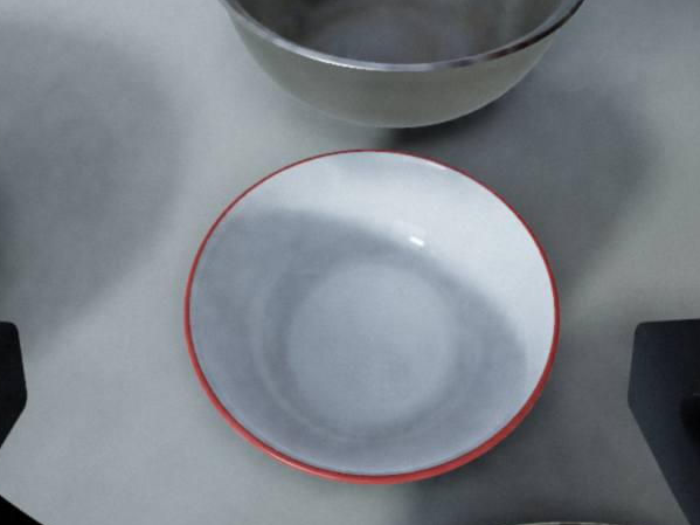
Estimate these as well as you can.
What's the depth of the surface at [697, 287] in this frame, in m? Roughly is fine.
0.17

What's the depth of the white bowl at [437, 339] in this frame, in m? Roughly is fine.
0.16

How far away from the viewer does the surface at [123, 512] sit, in m? Roughly is fine.
0.14

How far apart are the surface at [123, 512] and the white bowl at [437, 339] in real space, point to point, in m? Roughly is fine.
0.09

closest to cam between the surface at [660, 218] and the surface at [506, 325]?
surface at [506, 325]

Tell me the distance between the surface at [163, 9] and the surface at [580, 118]. (Unit: m) Roughly is fine.
0.17

In this picture, how far from the camera is the surface at [163, 9], in m? Roughly is fine.
0.24

